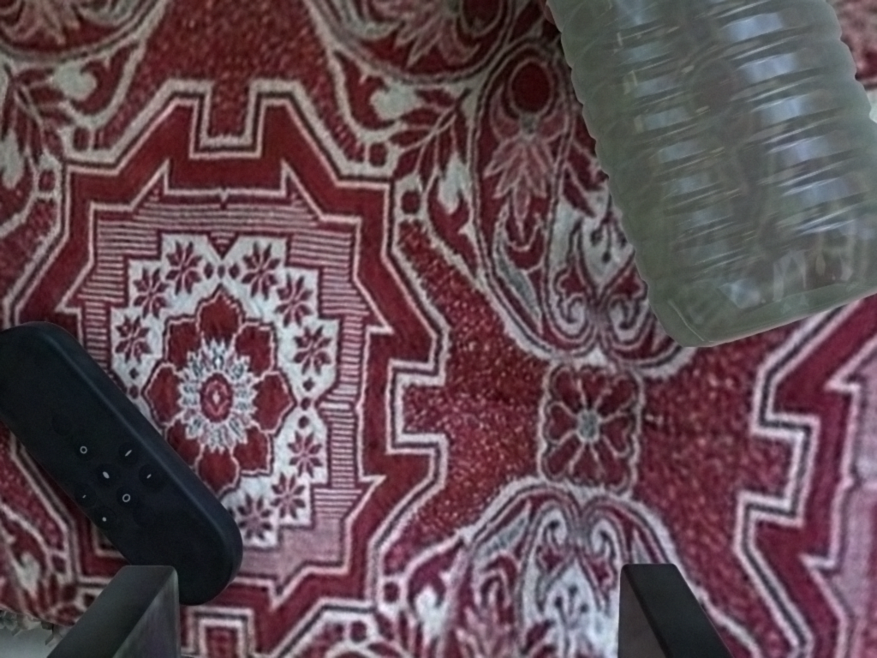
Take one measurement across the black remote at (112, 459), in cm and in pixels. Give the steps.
True size: about 3.7 cm
Edge pixels: (70, 497), (152, 425)
Apparent size = sqrt((152 - 70)^2 + (497 - 425)^2) = 109 px
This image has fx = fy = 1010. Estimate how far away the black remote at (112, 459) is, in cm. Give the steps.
Depth = focal length * true size / apparent size = 1010 * 3.7 / 109 = 34.3 cm
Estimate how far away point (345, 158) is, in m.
0.328
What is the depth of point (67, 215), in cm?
33.8
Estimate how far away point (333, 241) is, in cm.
33.0
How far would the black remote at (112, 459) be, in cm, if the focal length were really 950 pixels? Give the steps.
Depth = focal length * true size / apparent size = 950 * 3.7 / 109 = 32.2 cm
